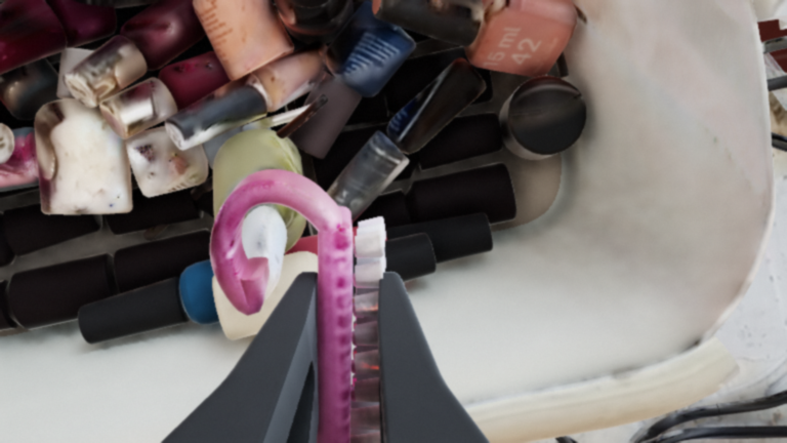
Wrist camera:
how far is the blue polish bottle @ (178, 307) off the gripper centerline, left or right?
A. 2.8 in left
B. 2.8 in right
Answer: A
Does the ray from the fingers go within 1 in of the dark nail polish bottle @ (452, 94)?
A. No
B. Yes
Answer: A
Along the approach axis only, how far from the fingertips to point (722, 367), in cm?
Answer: 1.6 cm
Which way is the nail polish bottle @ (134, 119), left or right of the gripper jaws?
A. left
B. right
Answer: A
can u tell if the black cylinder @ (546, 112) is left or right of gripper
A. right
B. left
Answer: A
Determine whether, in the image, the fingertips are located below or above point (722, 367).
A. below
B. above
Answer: B
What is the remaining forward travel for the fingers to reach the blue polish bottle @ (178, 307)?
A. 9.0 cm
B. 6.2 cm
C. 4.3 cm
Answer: A
